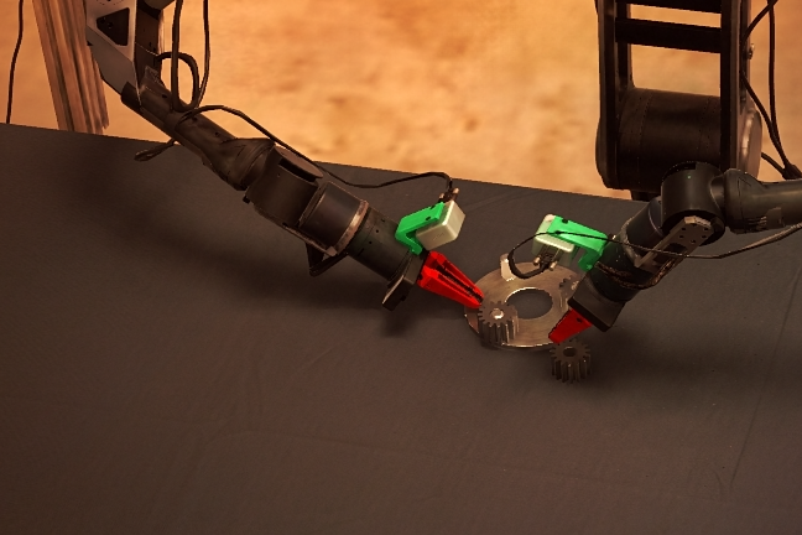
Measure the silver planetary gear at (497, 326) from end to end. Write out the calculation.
Actual span: about 4.6 cm
Endpoints: (497, 301), (497, 343)
Apparent span = 343 - 301 = 42 px
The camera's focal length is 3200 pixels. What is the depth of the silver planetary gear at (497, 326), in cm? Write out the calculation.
Depth = focal length * actual span / apparent span = 3200 * 4.6 / 42 = 350.5 cm
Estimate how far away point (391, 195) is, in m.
3.56
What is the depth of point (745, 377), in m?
3.28
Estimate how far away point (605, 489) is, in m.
3.17
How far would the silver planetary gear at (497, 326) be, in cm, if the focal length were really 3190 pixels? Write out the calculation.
Depth = focal length * actual span / apparent span = 3190 * 4.6 / 42 = 349.4 cm
